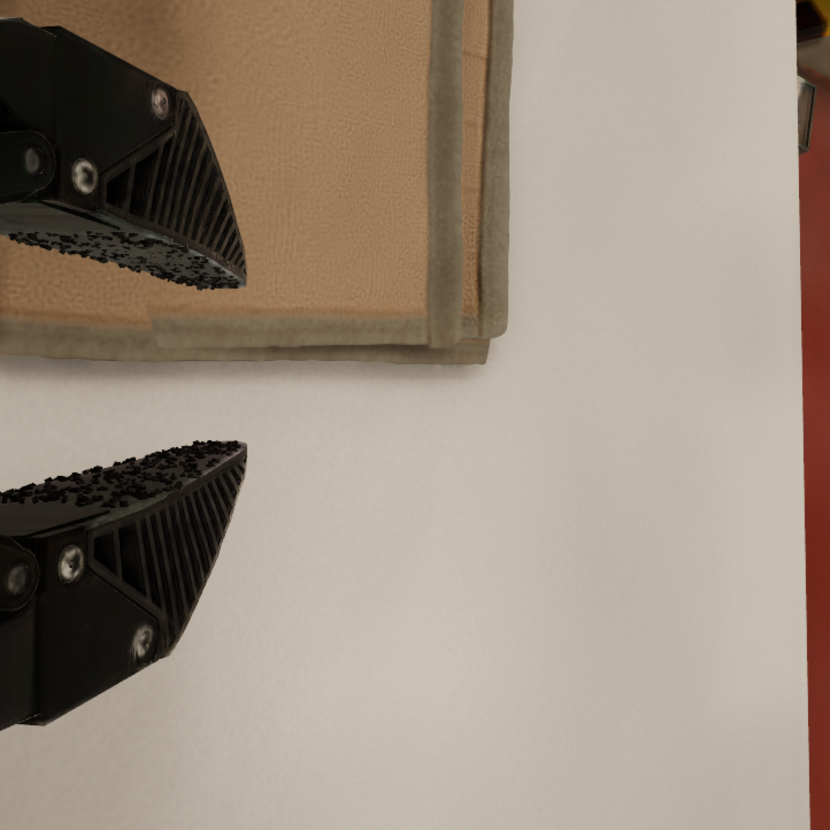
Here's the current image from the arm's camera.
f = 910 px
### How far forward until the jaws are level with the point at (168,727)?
10.3 centimetres.

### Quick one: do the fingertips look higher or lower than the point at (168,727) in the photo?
Higher.

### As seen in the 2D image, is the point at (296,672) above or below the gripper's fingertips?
Below.

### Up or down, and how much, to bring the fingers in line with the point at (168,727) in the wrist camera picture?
Down: 12.1 centimetres.

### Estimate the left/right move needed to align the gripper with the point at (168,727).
Left: 6.8 centimetres.

